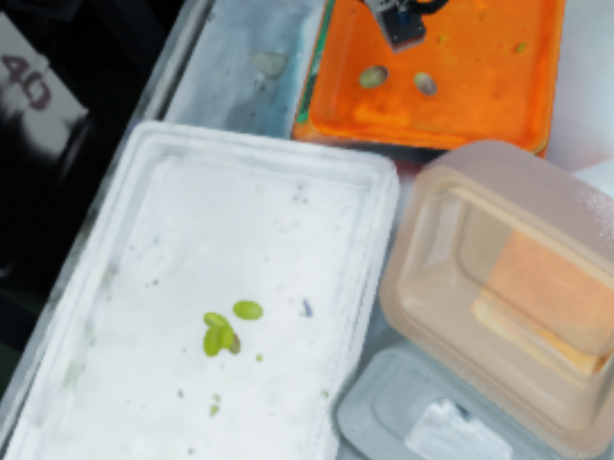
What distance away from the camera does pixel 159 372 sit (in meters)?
0.90

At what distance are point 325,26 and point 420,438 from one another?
1.626 ft

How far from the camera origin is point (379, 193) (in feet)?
2.90

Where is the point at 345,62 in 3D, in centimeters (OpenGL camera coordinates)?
(4.0, 17.1, -87.9)

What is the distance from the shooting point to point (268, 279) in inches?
36.01

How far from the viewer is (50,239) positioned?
1.77 meters

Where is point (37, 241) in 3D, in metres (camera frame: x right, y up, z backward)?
(-0.512, -0.019, -1.726)

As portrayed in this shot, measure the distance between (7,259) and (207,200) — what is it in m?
0.82

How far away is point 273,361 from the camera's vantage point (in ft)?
2.89

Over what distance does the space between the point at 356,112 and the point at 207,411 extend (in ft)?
1.07

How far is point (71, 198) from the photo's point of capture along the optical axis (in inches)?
70.77

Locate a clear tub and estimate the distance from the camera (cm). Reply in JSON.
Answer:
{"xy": [533, 259], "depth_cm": 65.0}

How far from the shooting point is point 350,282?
86.4cm

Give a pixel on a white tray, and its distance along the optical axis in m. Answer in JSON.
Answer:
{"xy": [191, 440], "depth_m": 0.867}

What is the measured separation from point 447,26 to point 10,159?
98.4cm

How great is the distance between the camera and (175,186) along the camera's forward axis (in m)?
0.98
